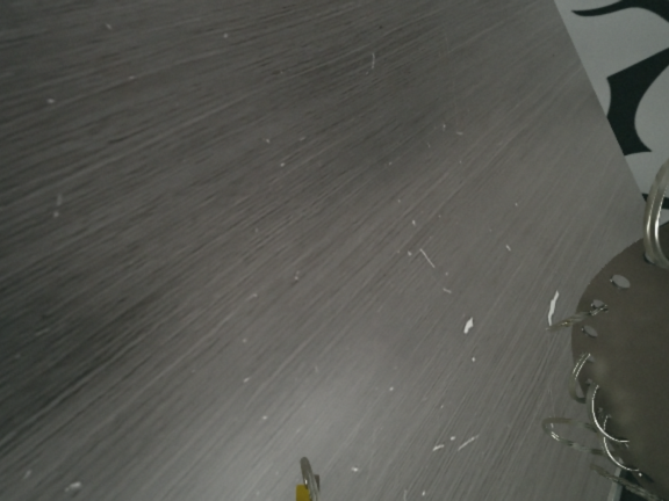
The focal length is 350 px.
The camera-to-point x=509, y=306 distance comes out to 0.28 meters.
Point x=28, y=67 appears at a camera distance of 0.13 meters.
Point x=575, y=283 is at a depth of 0.34 meters.
